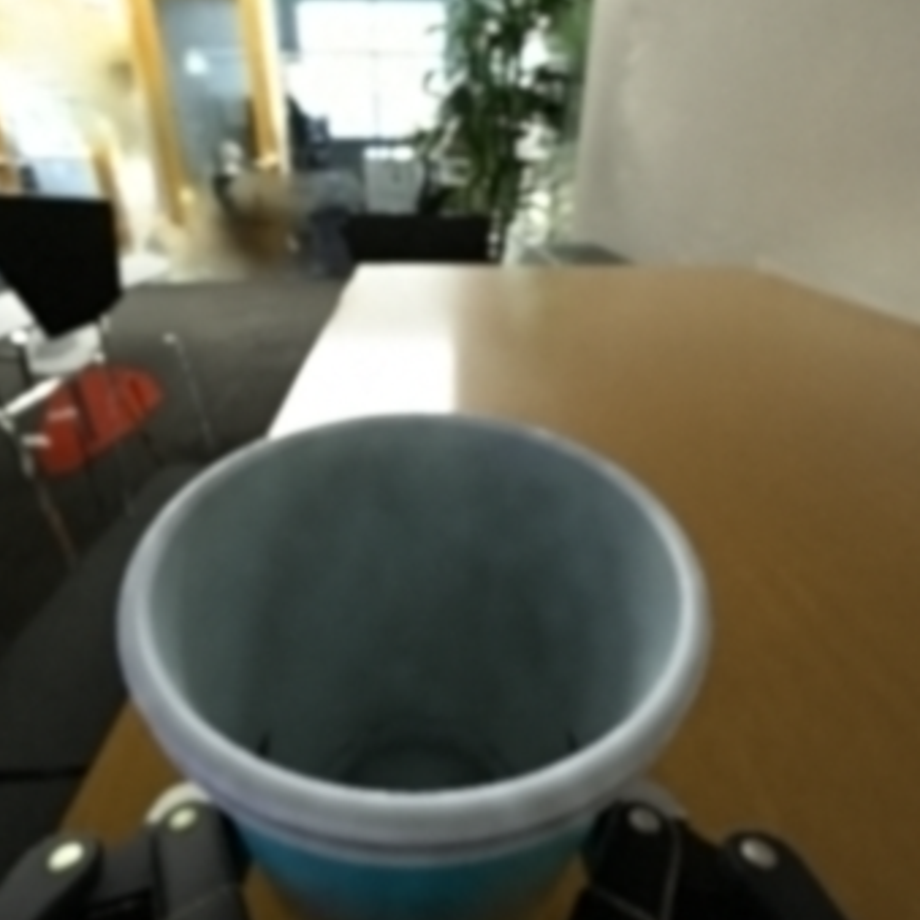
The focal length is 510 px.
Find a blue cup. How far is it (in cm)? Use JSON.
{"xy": [451, 837], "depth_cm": 5.1}
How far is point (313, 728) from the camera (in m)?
0.15
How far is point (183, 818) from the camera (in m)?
0.10
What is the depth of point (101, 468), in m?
1.68
